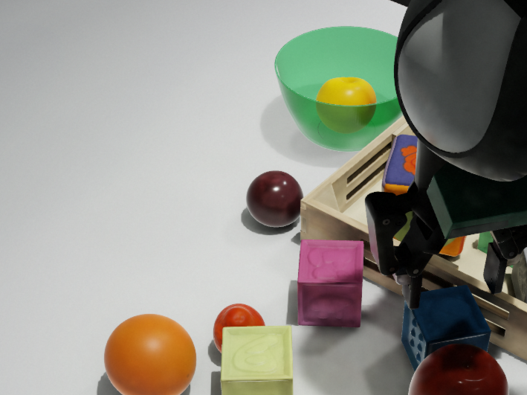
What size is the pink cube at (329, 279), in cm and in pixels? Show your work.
Physical span ≈ 7.4 cm
Endpoints: (328, 326), (331, 240)
Apparent span = sqrt((331 - 328)^2 + (326 - 240)^2) = 86 px
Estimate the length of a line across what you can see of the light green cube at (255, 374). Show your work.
Physical span ≈ 5.4 cm
Endpoints: (220, 375), (292, 373)
Apparent span = sqrt((292 - 220)^2 + (375 - 373)^2) = 72 px
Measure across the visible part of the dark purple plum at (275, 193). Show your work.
Physical span ≈ 5.3 cm
Endpoints: (275, 170), (275, 226)
Apparent span = 226 - 170 = 56 px
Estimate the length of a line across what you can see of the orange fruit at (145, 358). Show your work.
Physical span ≈ 7.0 cm
Endpoints: (104, 358), (196, 358)
Apparent span = 196 - 104 = 92 px
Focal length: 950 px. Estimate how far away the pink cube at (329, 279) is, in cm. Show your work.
Depth = focal length * physical span / apparent span = 950 * 7.4 / 86 = 81.7 cm
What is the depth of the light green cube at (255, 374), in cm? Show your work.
Depth = focal length * physical span / apparent span = 950 * 5.4 / 72 = 71.2 cm
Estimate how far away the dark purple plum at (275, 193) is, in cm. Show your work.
Depth = focal length * physical span / apparent span = 950 * 5.3 / 56 = 89.9 cm
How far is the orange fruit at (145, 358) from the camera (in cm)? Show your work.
Depth = focal length * physical span / apparent span = 950 * 7.0 / 92 = 72.3 cm
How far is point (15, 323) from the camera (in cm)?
81.6
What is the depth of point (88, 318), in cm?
82.1
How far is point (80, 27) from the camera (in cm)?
117.7
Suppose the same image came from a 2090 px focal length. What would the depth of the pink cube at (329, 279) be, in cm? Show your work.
Depth = focal length * physical span / apparent span = 2090 * 7.4 / 86 = 179.8 cm
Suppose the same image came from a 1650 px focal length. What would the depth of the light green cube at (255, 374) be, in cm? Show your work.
Depth = focal length * physical span / apparent span = 1650 * 5.4 / 72 = 123.8 cm
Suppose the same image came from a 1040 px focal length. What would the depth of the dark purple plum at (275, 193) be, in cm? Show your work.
Depth = focal length * physical span / apparent span = 1040 * 5.3 / 56 = 98.4 cm
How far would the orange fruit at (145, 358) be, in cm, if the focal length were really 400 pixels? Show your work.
Depth = focal length * physical span / apparent span = 400 * 7.0 / 92 = 30.4 cm
